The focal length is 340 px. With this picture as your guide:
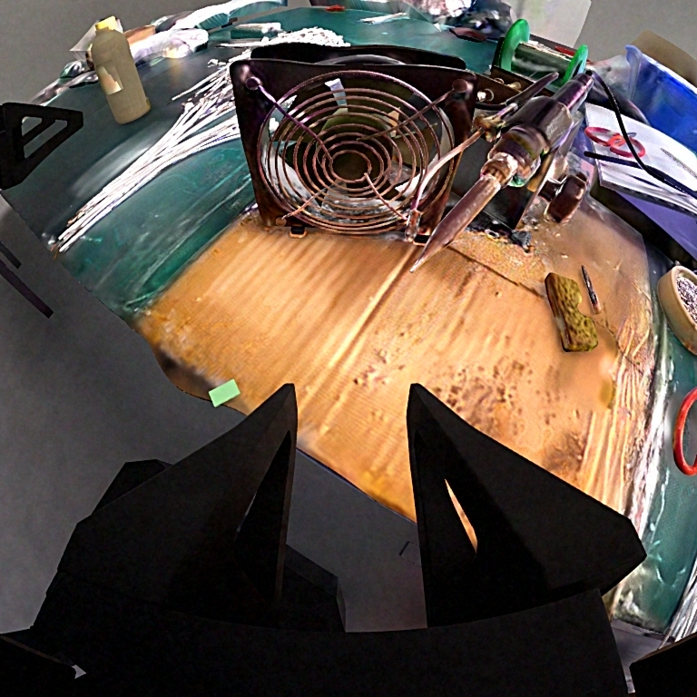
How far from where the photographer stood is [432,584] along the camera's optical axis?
7.1 centimetres

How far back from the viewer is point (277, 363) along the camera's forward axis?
0.649 feet

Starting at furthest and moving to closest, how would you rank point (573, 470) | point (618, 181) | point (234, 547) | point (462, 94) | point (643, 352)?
point (618, 181) > point (643, 352) > point (573, 470) > point (462, 94) > point (234, 547)

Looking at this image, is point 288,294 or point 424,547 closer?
point 424,547

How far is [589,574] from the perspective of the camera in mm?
27

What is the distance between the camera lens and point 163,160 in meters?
0.299

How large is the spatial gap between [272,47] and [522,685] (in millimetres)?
254

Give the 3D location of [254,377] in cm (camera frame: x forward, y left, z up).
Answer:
(19.4, 5.4, -1.7)

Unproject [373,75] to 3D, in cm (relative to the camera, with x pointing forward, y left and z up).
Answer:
(13.3, -1.2, 13.5)

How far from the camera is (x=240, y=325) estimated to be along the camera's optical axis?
209 mm

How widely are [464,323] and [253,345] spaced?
0.435ft

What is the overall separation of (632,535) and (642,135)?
611 millimetres

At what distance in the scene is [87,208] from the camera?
10.28 inches

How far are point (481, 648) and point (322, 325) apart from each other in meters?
0.193

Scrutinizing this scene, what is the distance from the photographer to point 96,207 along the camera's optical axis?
0.874ft

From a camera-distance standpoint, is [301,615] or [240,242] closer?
[240,242]

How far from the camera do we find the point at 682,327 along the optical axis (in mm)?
207
